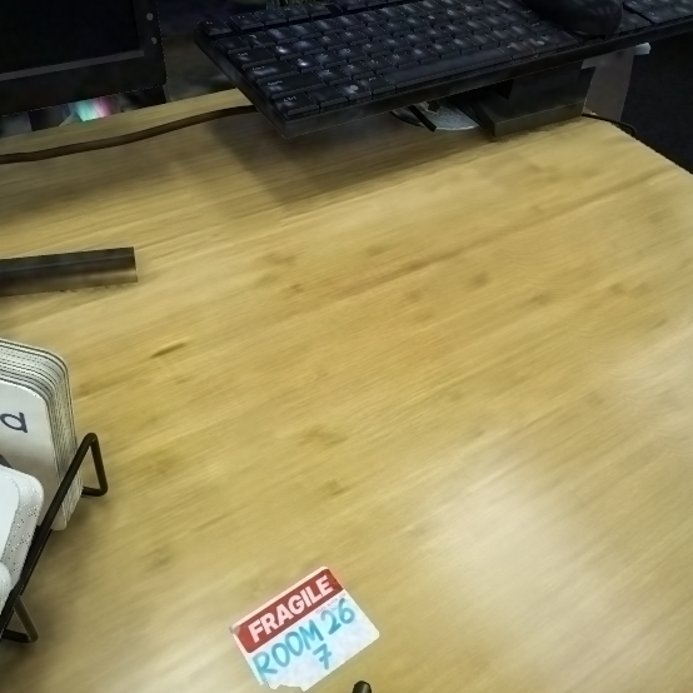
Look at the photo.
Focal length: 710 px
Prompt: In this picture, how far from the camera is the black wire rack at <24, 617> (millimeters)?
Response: Approx. 246 mm

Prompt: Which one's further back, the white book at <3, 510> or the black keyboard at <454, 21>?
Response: The black keyboard

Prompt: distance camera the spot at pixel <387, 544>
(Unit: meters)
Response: Approx. 0.314 m

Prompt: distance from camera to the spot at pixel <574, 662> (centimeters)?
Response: Approx. 28.8 cm

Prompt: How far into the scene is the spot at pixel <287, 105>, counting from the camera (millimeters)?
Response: Approx. 431 mm

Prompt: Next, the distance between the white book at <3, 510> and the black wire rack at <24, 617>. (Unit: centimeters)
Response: Approx. 5.0 cm

